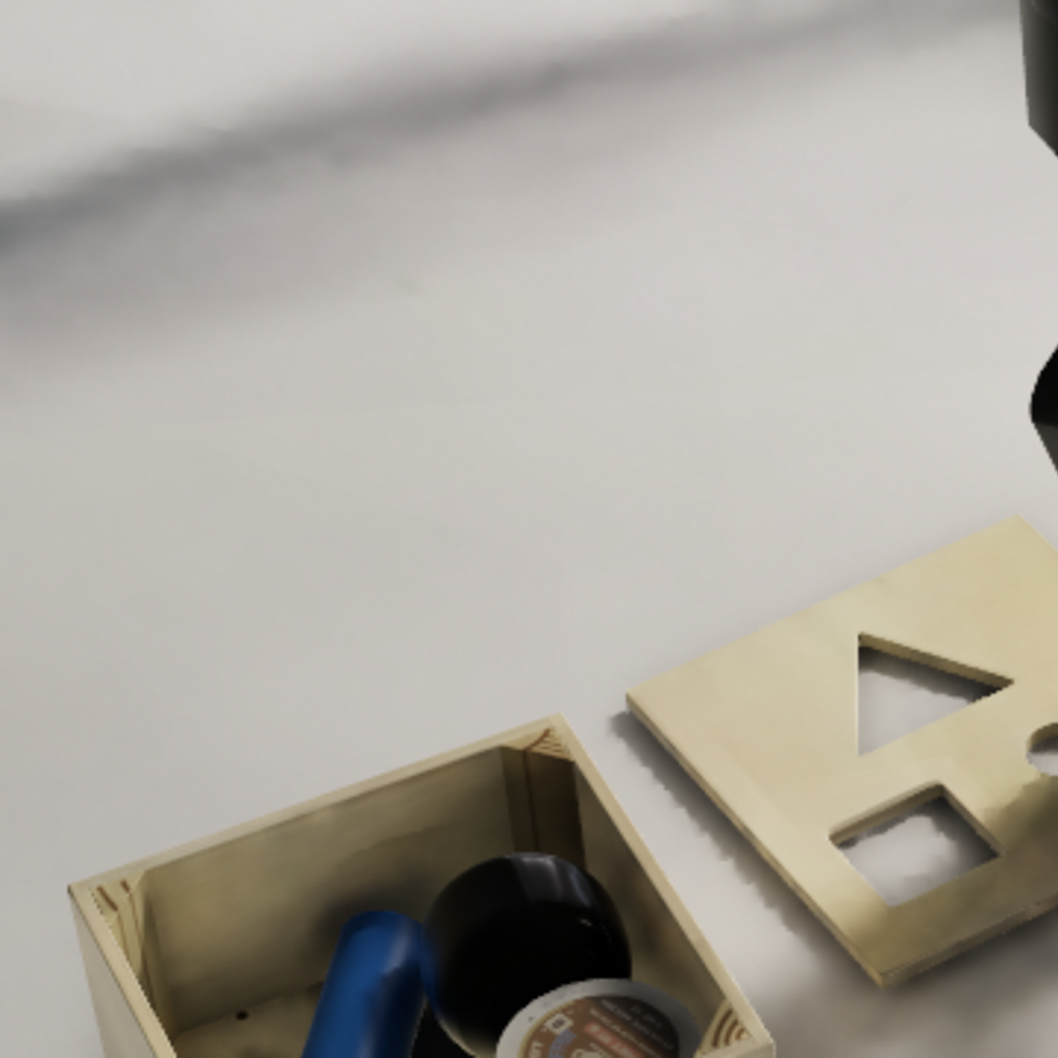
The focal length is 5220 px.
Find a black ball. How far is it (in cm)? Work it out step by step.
Location: (524, 953)
Opposite edges: (426, 993), (607, 891)
Span in pixels = sqrt((607 - 426)^2 + (993 - 891)^2) = 208 px
Actual span ≈ 5.1 cm
Distance from the camera = focal length * actual span / span in pixels = 5220 * 5.1 / 208 = 128.0 cm
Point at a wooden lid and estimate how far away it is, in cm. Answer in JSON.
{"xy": [792, 745], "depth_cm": 139.1}
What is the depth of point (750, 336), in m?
1.535
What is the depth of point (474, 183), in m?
1.599
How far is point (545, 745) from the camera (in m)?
1.312
